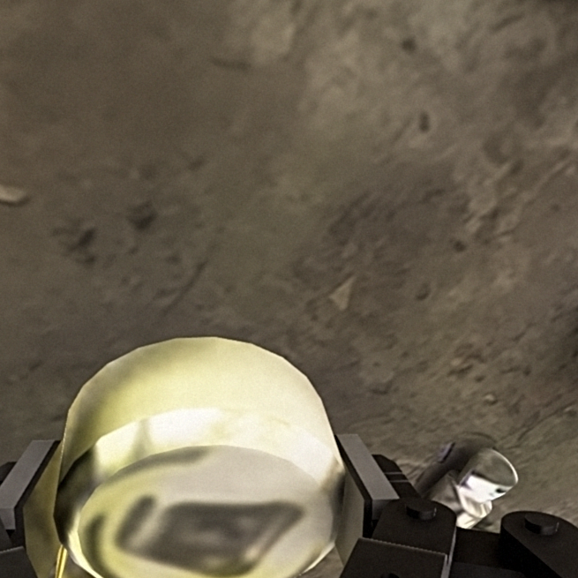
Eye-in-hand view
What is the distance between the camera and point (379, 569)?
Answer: 3 in
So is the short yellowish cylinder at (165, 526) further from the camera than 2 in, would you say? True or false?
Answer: true
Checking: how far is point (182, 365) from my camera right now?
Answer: 5 in
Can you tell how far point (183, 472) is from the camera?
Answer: 5 in
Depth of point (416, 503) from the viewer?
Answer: 4 in
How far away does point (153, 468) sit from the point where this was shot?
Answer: 5 in
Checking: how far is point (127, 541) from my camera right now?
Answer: 5 in
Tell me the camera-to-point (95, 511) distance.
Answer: 5 in
